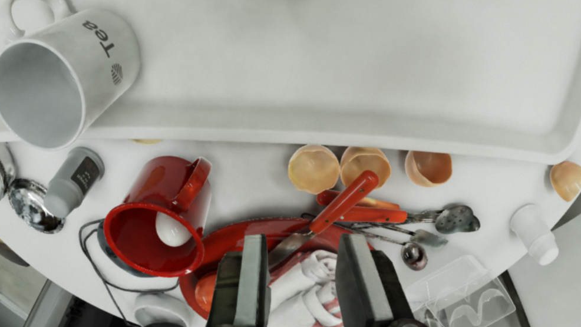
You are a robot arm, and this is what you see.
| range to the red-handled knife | 27.8 cm |
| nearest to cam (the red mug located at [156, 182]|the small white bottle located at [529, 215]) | the red mug |
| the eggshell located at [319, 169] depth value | 31.4 cm |
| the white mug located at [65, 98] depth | 24.5 cm |
